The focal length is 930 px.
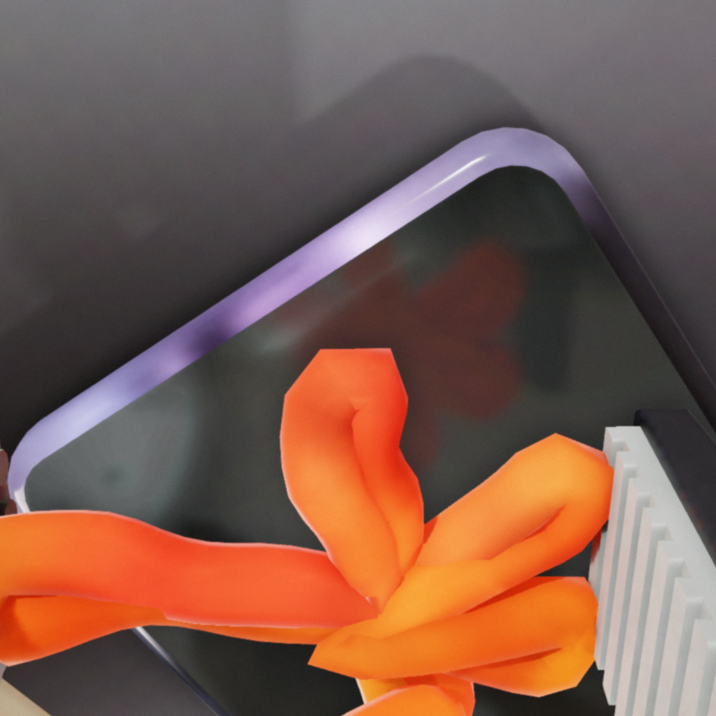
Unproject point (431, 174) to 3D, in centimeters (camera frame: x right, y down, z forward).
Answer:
(0.8, -2.0, 10.1)

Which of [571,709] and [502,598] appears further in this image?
[571,709]

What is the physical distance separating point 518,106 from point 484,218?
1.5cm

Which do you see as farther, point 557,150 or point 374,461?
point 557,150

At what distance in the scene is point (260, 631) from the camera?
0.262 ft

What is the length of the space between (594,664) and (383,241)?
6.7cm

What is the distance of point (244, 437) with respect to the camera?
113 mm

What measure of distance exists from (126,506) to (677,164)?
0.079 m

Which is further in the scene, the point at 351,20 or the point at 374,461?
the point at 351,20

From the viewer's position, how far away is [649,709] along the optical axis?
0.070m

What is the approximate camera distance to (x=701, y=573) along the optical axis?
0.206ft

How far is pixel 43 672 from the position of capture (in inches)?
5.57

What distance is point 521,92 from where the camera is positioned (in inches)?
4.13

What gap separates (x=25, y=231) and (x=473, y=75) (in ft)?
0.186

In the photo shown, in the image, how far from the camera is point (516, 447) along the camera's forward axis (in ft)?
0.371

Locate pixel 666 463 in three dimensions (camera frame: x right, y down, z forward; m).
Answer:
(0.025, 0.008, 0.074)

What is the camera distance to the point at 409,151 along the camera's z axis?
10.8 centimetres
